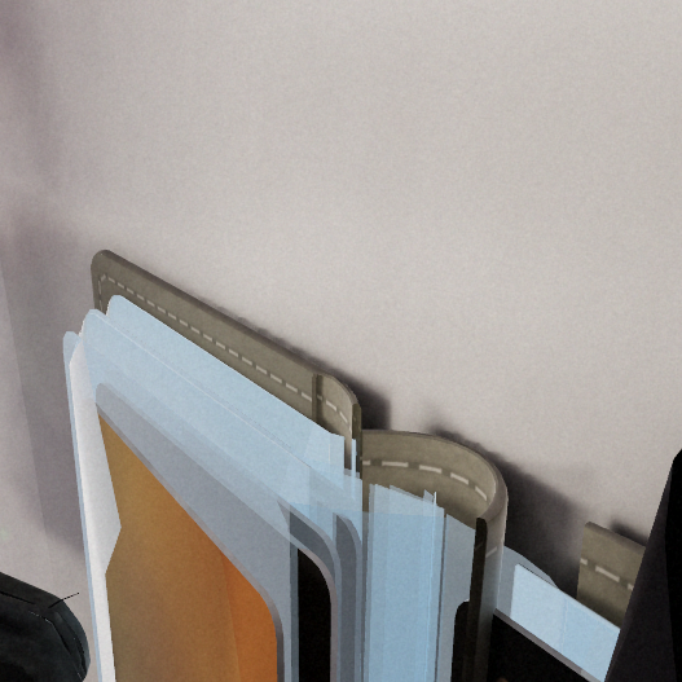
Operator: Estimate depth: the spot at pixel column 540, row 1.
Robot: 81 mm
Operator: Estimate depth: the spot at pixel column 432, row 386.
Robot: 101 mm
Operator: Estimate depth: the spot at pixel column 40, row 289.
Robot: 184 mm
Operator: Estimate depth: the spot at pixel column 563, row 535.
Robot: 91 mm
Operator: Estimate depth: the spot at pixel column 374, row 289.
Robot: 105 mm
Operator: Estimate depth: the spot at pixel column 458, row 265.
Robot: 94 mm
